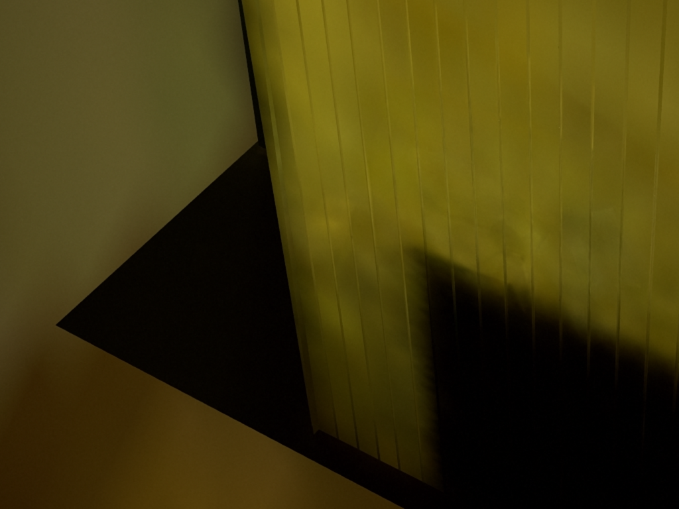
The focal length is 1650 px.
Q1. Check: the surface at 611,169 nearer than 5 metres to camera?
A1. yes

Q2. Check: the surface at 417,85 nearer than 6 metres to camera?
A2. yes

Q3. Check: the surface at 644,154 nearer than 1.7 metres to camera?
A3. no

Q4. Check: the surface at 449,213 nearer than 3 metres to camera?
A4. no

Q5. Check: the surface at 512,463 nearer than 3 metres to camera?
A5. no

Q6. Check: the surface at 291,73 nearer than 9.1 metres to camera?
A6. yes

